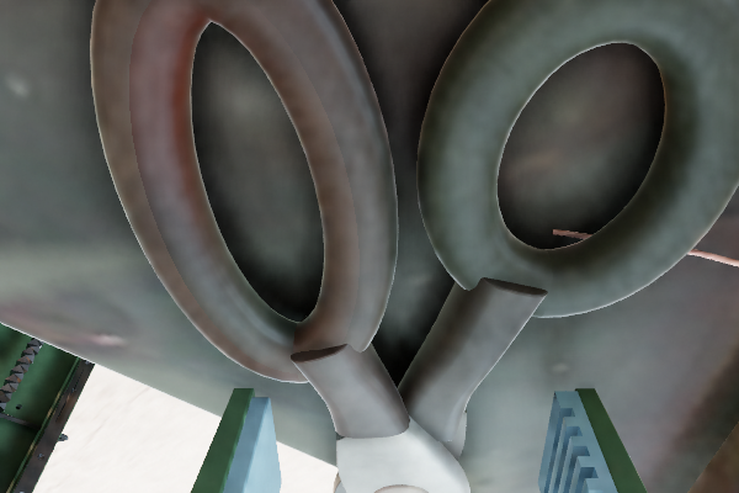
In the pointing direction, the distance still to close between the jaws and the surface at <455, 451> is 0.6 centimeters.
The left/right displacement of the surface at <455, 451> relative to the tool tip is 0.9 centimeters to the right.
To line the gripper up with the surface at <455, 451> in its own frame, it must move 1.0 centimeters down.
